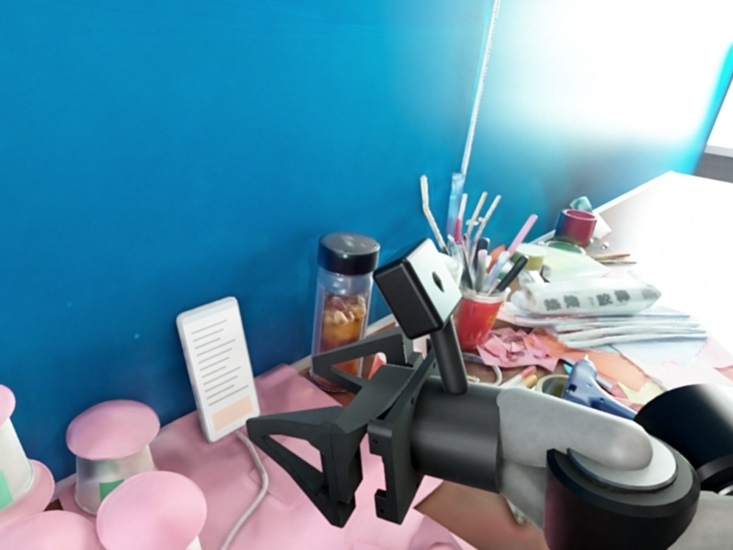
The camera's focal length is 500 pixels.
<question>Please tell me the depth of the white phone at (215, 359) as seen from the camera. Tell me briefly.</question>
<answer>Somewhere near 51.1cm.</answer>
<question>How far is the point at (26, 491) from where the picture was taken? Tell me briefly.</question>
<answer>34.8cm.</answer>
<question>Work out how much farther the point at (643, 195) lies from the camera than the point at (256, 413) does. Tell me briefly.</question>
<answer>About 129.3cm further away.</answer>
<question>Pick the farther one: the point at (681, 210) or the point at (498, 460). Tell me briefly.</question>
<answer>The point at (681, 210).</answer>
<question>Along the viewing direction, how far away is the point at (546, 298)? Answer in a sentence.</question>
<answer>It's about 81.5cm away.</answer>
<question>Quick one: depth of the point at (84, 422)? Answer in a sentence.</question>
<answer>It's 41.2cm away.</answer>
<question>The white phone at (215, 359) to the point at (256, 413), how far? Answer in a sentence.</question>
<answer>I'd say 8.8cm.</answer>
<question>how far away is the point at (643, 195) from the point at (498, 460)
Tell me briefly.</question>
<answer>Roughly 186.3cm in a straight line.</answer>
